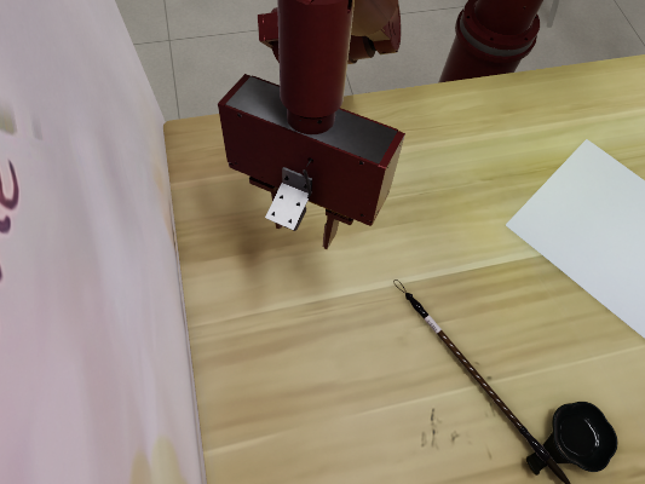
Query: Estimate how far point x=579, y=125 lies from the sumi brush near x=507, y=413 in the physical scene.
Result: 0.453 metres or so.
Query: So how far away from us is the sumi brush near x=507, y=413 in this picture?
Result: That's 0.517 metres.
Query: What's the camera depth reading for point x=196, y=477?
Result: Point x=196, y=477 sits about 0.476 metres away.
